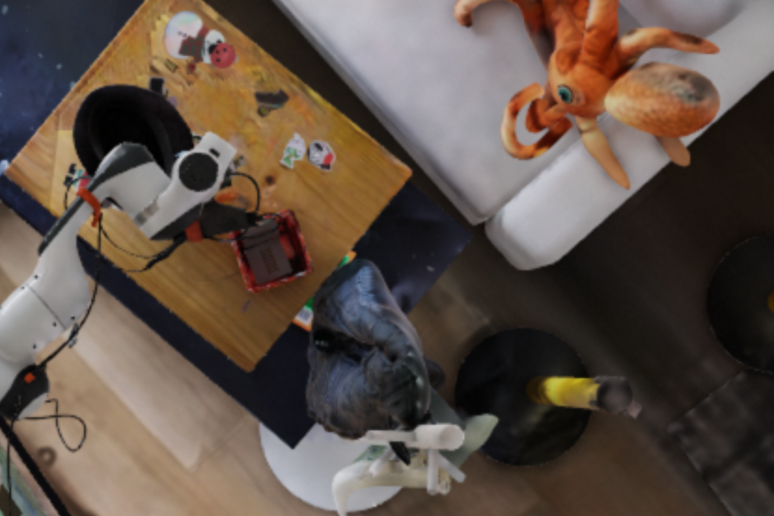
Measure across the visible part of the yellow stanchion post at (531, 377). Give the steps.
True size ≈ 30.9 cm
Opposite edges: (506, 329), (570, 448)
Size in the image = √((570 - 506)² + (448 - 329)²) = 135 px
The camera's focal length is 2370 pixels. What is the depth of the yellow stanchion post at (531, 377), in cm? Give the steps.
Depth = focal length × true size / size in the image = 2370 × 30.9 / 135 = 542.5 cm
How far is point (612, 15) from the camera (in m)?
4.88
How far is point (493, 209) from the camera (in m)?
5.10
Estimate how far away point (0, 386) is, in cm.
406.7
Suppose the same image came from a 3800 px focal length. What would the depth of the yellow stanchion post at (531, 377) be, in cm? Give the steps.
Depth = focal length × true size / size in the image = 3800 × 30.9 / 135 = 869.8 cm
